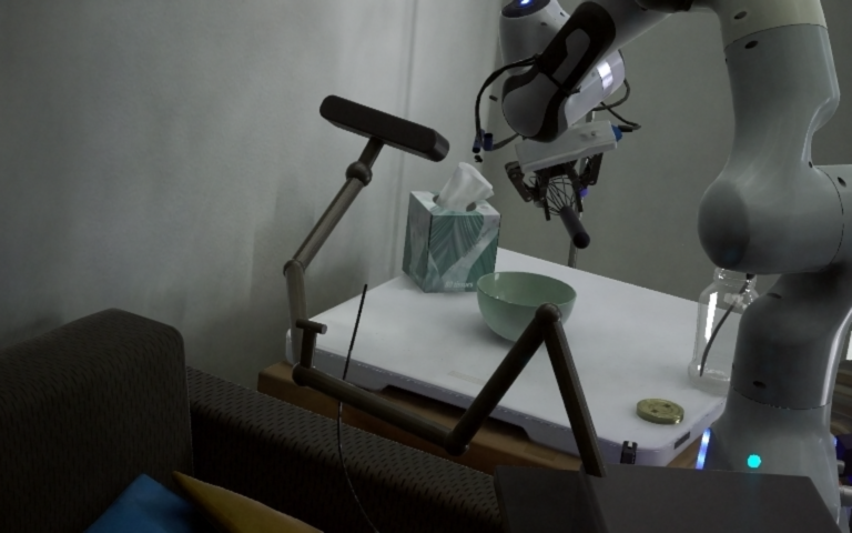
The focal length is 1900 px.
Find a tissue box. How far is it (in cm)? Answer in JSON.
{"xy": [443, 264], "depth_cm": 296.6}
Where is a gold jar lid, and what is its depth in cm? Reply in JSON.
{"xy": [671, 415], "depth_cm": 258.0}
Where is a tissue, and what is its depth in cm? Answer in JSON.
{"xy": [464, 184], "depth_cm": 296.9}
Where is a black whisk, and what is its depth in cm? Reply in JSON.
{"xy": [579, 241], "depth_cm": 256.1}
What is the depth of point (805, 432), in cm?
200.1
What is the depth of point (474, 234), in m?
2.97
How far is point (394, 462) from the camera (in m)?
2.51
